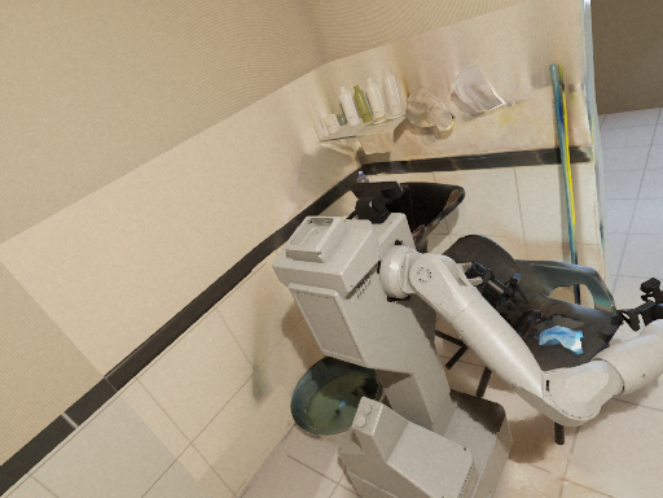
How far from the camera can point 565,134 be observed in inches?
67.64

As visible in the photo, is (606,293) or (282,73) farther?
(282,73)

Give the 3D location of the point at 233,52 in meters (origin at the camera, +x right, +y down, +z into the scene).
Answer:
(-0.425, -0.853, 1.828)

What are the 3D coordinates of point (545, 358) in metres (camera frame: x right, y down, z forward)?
(0.804, 0.410, 1.577)

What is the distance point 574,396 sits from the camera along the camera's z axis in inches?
35.93

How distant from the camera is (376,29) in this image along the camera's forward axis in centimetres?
198.1

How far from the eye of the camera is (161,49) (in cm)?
159.3

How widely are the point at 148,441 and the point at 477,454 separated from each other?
125.4 centimetres

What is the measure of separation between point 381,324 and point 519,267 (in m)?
0.981

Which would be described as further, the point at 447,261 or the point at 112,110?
the point at 112,110

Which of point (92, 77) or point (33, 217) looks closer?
point (33, 217)

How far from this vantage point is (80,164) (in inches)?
55.88

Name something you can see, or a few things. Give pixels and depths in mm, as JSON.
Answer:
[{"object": "cream bottle", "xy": [374, 97], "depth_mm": 2051}, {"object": "blue striped cloth", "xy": [554, 332], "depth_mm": 1622}, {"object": "pale cloth", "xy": [429, 110], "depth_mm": 1930}, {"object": "teal pole", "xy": [554, 70], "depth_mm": 1654}]

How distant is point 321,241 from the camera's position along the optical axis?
1.053 meters

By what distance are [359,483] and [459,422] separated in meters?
0.455

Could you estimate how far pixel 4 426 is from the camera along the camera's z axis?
1.311 meters

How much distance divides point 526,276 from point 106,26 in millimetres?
1916

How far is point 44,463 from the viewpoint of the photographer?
1.391 metres
